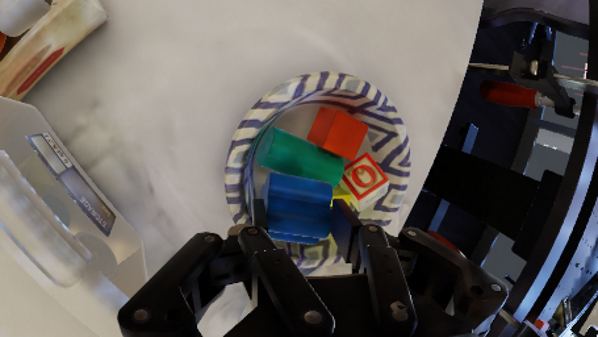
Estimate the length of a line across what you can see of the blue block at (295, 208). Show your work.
Real span: about 4.2 cm
Opposite edges: (291, 241), (300, 177)
Apparent span = sqrt((300 - 291)^2 + (241 - 177)^2) = 65 px
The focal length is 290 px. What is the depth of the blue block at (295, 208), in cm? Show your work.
Depth = focal length * real span / apparent span = 290 * 4.2 / 65 = 18.7 cm
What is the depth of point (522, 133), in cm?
124.4
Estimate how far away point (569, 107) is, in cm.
15.5
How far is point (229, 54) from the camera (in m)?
0.192
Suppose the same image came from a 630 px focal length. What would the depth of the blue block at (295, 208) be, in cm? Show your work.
Depth = focal length * real span / apparent span = 630 * 4.2 / 65 = 40.7 cm
